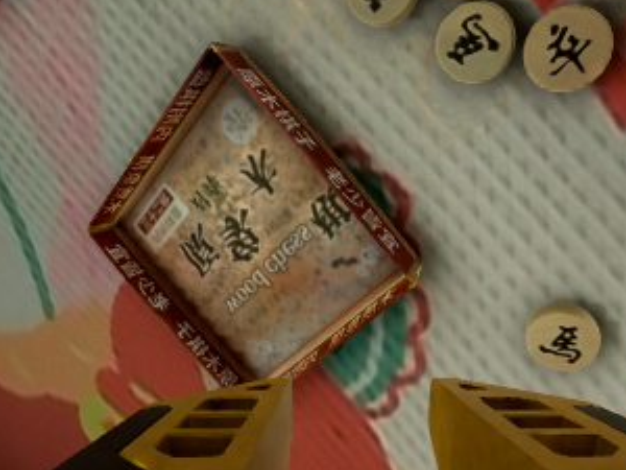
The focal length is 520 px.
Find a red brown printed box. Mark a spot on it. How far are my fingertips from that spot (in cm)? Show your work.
Where the fingertips would meet: at (360, 400), depth ≈ 12.9 cm
Red brown printed box: at (284, 237), depth ≈ 24.3 cm
Ahead = object depth − fingertip depth = 24.3 − 12.9 = 11.4 cm
Right of the fingertips ≈ -2.7 cm
Down from the fingertips ≈ -4.1 cm
Distance = √(ahead² + right² + down²) = √(11.4² + (-2.7)² + (-4.1)²) = 12.4 cm
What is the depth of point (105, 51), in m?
0.249
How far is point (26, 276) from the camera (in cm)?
33.3
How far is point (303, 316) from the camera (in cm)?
25.4
